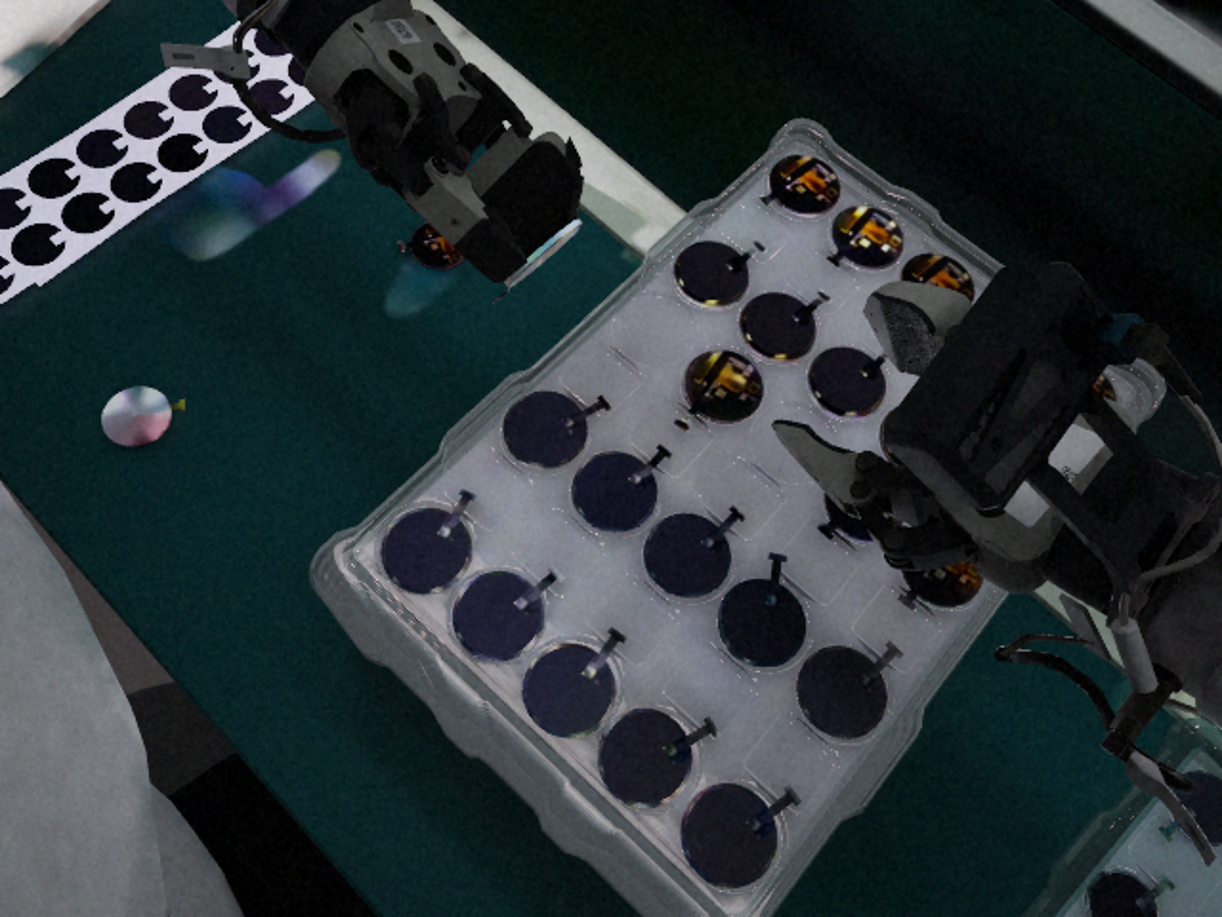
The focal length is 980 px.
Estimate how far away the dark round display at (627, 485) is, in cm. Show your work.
Real size ≈ 4.4 cm
Edges: (578, 468), (656, 496)
Size in the image = sqrt((656 - 578)^2 + (496 - 468)^2) = 83 px
Depth = focal length * real size / size in the image = 980 * 4.4 / 83 = 52.0 cm
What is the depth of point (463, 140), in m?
0.470
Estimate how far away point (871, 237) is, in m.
0.592
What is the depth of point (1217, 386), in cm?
76.5
